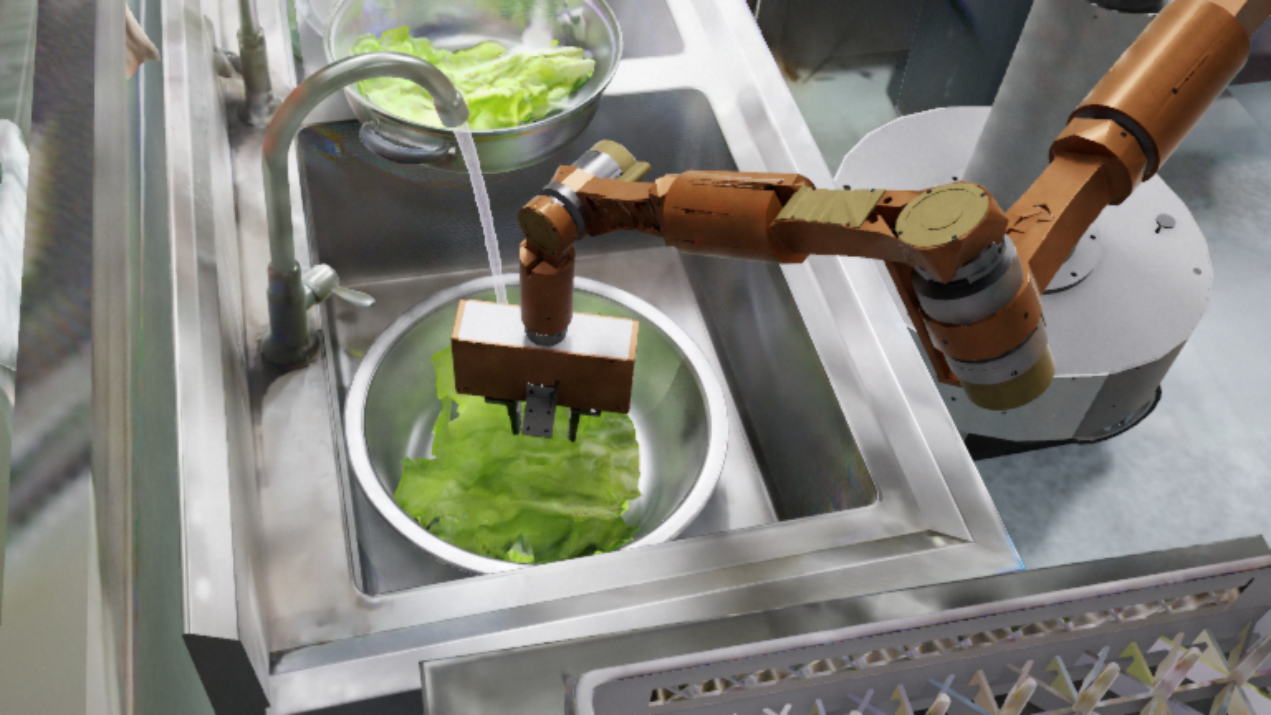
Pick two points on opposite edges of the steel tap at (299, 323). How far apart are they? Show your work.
True span: about 7.2 cm
Endpoints: (296, 364), (303, 274)
Apparent span = sqrt((303 - 296)^2 + (364 - 274)^2) = 90 px
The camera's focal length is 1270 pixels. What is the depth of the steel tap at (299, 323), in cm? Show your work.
Depth = focal length * true span / apparent span = 1270 * 7.2 / 90 = 101.6 cm
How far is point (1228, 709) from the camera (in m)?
0.831
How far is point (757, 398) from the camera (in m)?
1.257
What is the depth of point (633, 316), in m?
1.277
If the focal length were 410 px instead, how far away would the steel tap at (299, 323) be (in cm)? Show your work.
Depth = focal length * true span / apparent span = 410 * 7.2 / 90 = 32.8 cm
